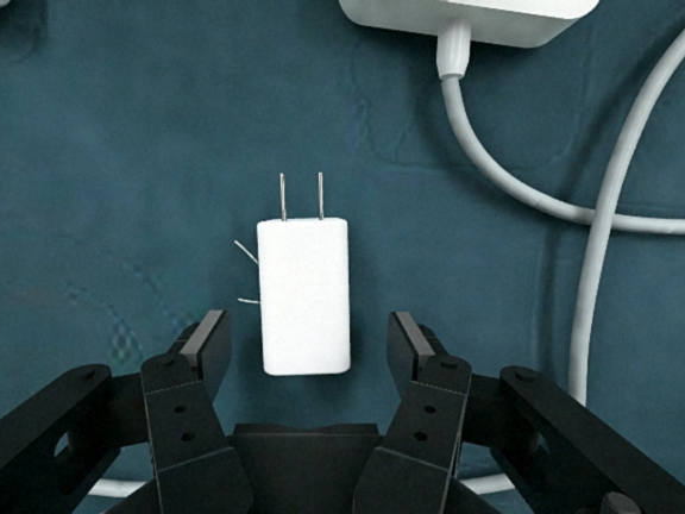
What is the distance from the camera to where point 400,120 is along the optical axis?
0.169m

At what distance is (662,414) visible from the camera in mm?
194

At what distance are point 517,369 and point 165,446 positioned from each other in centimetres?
8.6

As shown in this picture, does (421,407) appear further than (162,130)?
No

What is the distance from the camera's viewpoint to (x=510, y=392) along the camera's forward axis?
101 mm

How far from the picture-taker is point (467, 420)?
0.106 m

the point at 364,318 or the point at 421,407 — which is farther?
the point at 364,318

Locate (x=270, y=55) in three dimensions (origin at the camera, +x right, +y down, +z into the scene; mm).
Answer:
(-30, -84, 162)

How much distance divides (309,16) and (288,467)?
0.541 ft

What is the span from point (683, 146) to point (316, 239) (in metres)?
0.173

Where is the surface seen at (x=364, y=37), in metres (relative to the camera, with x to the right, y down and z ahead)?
(0.009, -0.092, 0.164)

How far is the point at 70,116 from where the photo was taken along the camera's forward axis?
6.24 inches

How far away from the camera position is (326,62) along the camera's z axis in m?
0.164

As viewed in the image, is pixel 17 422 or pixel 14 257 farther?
pixel 14 257

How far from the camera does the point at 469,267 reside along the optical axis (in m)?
0.179

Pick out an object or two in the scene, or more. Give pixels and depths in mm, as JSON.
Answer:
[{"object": "power strip cord", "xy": [450, 91], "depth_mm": 153}, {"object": "white adapter", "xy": [315, 289], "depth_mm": 125}]

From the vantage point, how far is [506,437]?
104 mm

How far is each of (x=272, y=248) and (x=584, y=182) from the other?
14.3cm
